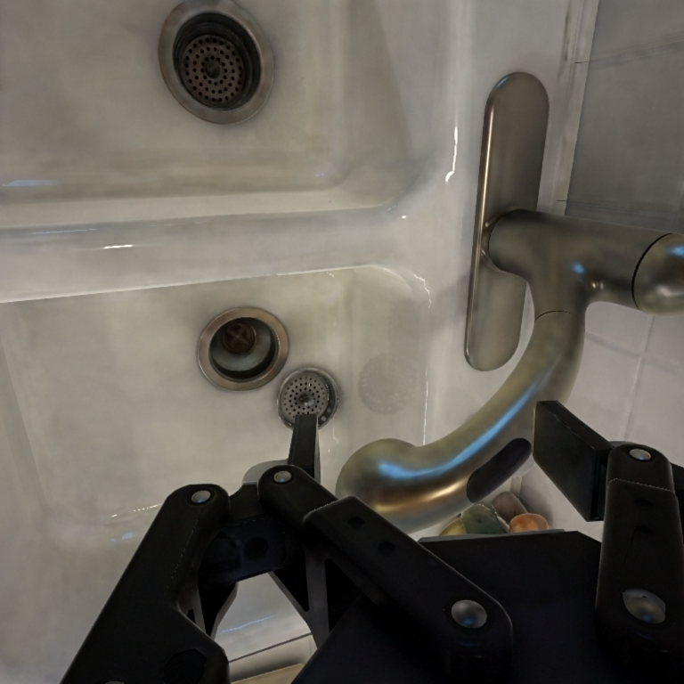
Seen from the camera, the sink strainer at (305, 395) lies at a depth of 0.644 m.
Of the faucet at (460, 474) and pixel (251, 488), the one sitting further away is the faucet at (460, 474).
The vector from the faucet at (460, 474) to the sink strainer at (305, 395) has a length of 0.425 m.
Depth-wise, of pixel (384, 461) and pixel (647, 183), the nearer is pixel (384, 461).
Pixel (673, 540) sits 0.081 m from the camera.
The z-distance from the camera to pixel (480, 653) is 0.063 m.
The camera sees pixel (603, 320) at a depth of 0.415 m.
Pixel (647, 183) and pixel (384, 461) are 0.302 m apart.
